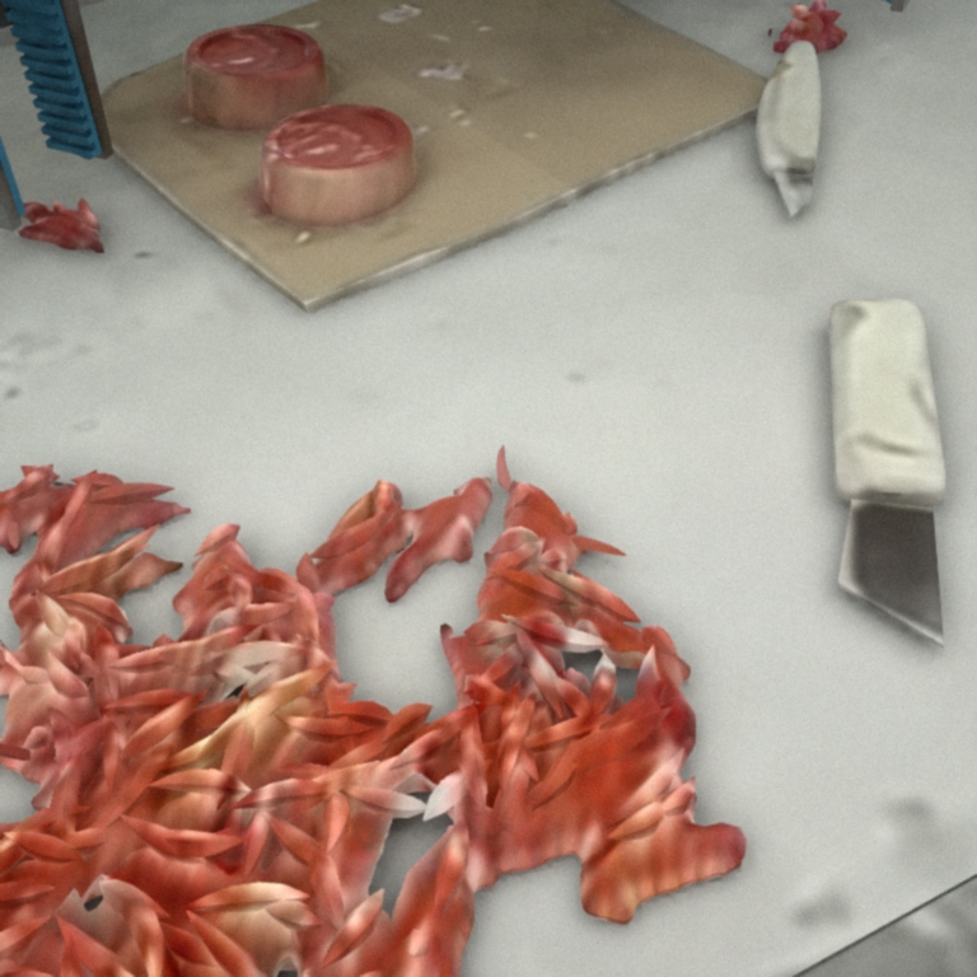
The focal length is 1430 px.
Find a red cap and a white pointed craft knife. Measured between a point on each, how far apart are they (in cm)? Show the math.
Red cap: pixel (342, 168), depth ≈ 36.6 cm
White pointed craft knife: pixel (789, 160), depth ≈ 37.7 cm
Offset across the image ≈ 11.7 cm
Depth offset = 37.7 - 36.6 = 1.1 cm
Distance = √(offset across the image² + depth offset²) = √(11.7² + 1.1²) = 11.8 cm
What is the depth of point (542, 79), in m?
0.427
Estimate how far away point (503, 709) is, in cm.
25.0
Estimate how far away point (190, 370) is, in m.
0.338
